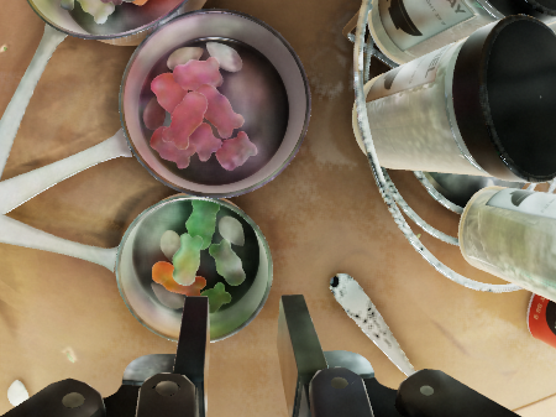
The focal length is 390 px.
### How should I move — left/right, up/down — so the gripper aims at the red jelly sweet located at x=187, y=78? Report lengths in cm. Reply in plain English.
For a straight-on approach to the red jelly sweet located at x=187, y=78, shift the end effector 2.2 cm to the left and 7.4 cm up.

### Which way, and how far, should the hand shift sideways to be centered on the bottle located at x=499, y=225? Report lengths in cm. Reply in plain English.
Measured left/right from the fingertips, the bottle located at x=499, y=225 sits 11.3 cm to the right.

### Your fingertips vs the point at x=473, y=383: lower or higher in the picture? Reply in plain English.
The fingertips are higher in the picture.

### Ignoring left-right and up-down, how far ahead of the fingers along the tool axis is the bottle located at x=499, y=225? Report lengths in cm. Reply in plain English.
Looking down the gripper's axis, the fingertips are behind the bottle located at x=499, y=225 by 2.6 cm.

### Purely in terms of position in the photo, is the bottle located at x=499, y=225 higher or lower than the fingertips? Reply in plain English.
The bottle located at x=499, y=225 is higher in the photo.

